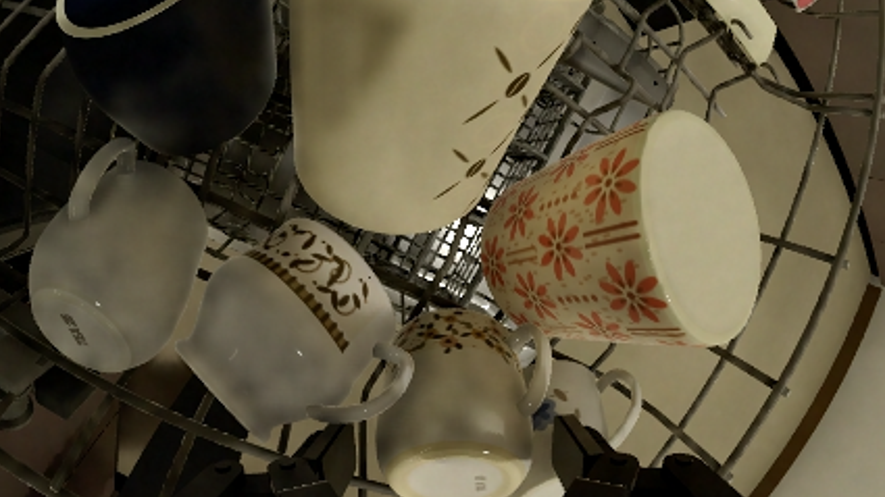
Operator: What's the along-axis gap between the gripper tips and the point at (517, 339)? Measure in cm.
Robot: 2.5
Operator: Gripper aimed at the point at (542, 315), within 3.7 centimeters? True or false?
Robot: False
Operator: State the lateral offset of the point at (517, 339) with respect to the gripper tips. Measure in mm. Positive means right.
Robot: +27
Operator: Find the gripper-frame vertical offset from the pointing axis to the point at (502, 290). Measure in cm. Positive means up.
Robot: +5.5
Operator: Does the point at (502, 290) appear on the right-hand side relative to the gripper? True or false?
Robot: True
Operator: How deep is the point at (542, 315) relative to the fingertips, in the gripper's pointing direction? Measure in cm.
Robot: 1.4
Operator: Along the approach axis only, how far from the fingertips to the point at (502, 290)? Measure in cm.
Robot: 2.8
